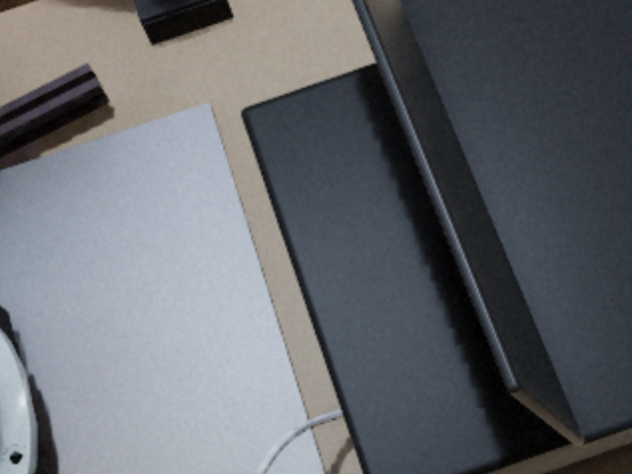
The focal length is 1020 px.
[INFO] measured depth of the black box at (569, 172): 63.8cm.
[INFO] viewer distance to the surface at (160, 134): 79.9cm.
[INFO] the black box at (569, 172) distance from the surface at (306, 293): 18.2cm.
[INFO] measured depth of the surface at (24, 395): 67.3cm.
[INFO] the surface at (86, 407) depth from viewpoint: 72.0cm.
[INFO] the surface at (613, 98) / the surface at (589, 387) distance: 19.2cm.
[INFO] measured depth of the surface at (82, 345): 73.9cm.
